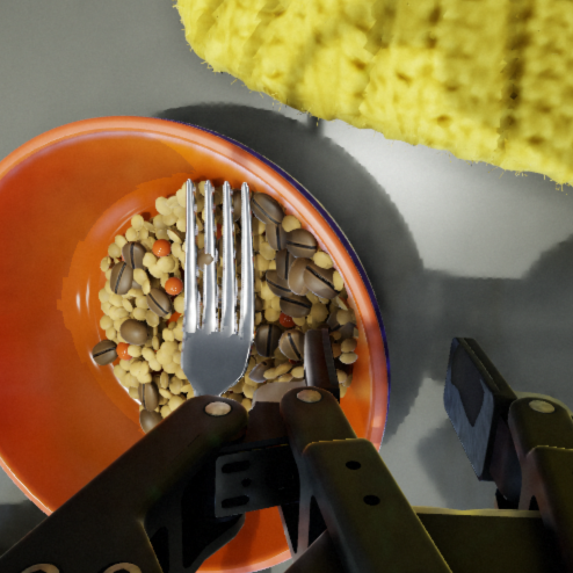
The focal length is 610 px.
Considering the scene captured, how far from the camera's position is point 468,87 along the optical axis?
15.2 cm

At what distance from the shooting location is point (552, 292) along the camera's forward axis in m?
0.185

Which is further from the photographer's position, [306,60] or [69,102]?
[69,102]

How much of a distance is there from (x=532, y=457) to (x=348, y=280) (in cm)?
6.2

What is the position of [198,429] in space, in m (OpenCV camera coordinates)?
(-0.016, 0.027, 0.115)

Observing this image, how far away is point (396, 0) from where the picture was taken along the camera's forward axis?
0.153 meters

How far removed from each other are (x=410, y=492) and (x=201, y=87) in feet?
0.517

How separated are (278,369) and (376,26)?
99 millimetres

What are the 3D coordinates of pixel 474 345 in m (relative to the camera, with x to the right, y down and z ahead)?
(0.050, 0.016, 0.163)

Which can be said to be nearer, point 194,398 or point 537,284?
point 194,398

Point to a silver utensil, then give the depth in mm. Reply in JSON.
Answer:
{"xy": [208, 347], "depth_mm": 199}

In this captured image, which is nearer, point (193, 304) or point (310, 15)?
point (310, 15)

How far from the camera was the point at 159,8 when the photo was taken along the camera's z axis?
0.196 metres

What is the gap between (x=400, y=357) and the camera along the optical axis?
20.5 cm

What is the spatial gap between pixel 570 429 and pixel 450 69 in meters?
0.090

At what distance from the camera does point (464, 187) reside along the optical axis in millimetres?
184

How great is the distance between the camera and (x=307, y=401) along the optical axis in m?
0.125

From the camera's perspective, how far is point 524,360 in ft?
0.633
